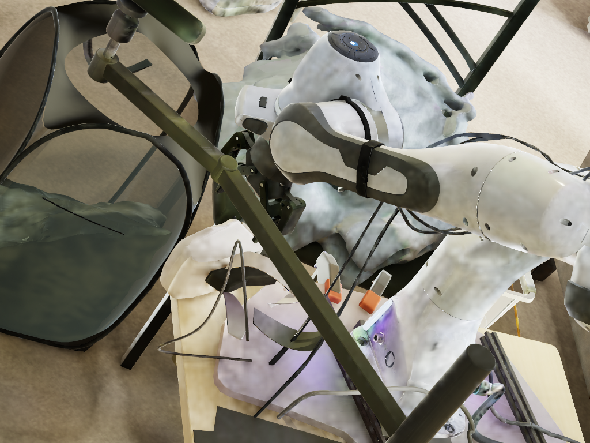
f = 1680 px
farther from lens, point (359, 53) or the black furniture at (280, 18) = The black furniture at (280, 18)
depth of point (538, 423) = 2.54 meters
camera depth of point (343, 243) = 3.03 meters
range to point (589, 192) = 1.89 meters
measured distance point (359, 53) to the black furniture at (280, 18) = 1.15 meters
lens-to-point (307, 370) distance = 2.38 meters
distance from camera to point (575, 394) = 3.86 meters
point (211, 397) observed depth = 2.28 meters
